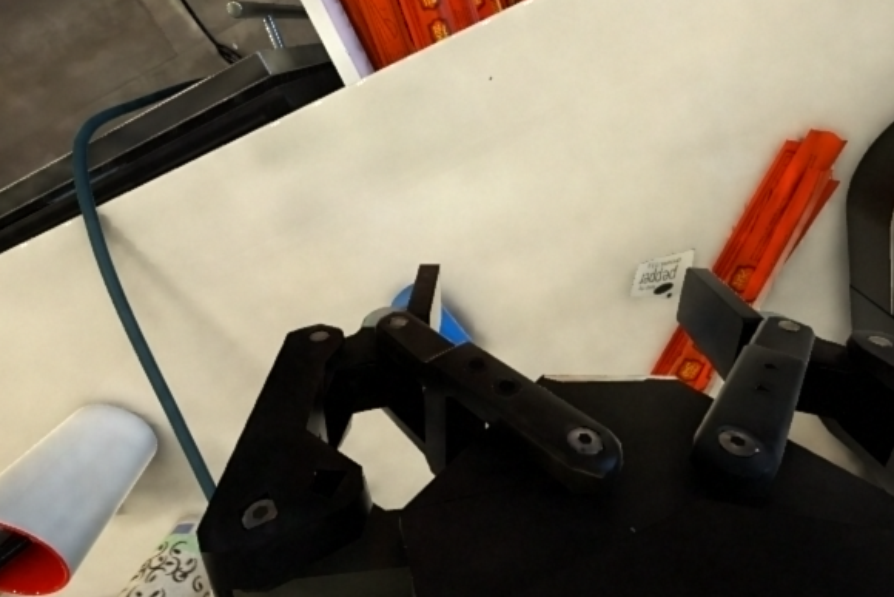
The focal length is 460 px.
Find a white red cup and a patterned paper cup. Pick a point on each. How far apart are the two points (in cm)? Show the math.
White red cup: pixel (80, 488), depth ≈ 34.2 cm
Patterned paper cup: pixel (170, 591), depth ≈ 40.3 cm
Gap across the image ≈ 12.4 cm
Depth gap = 40.3 - 34.2 = 6.1 cm
Straight-line distance = sqrt(gap across the image^2 + depth gap^2) = sqrt(12.4^2 + 6.1^2) = 13.8 cm
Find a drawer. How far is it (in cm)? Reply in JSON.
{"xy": [318, 3], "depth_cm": 31.1}
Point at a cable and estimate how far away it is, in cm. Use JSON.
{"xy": [165, 392], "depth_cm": 31.7}
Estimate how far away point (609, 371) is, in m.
0.366
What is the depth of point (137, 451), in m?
0.393
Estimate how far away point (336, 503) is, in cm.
6.8
